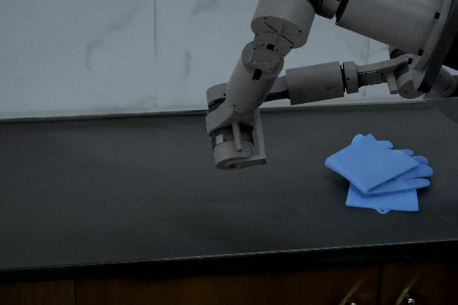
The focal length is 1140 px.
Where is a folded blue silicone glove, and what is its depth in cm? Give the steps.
Position in the image: (386, 175)
Edge pixels: (337, 151), (423, 187)
Apparent size = sqrt((423 - 337)^2 + (187 - 151)^2) = 93 px
Real size ≈ 17.5 cm
Distance from the camera = focal length * real size / apparent size = 1140 * 17.5 / 93 = 214.5 cm
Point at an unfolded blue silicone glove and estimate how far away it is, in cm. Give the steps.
Position in the image: (394, 198)
Edge pixels: (347, 196), (418, 203)
Apparent size = sqrt((418 - 347)^2 + (203 - 196)^2) = 71 px
Real size ≈ 12.8 cm
Distance from the camera = focal length * real size / apparent size = 1140 * 12.8 / 71 = 205.5 cm
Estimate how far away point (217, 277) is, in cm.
190.4
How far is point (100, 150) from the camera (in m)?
2.218
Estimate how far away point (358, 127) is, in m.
2.365
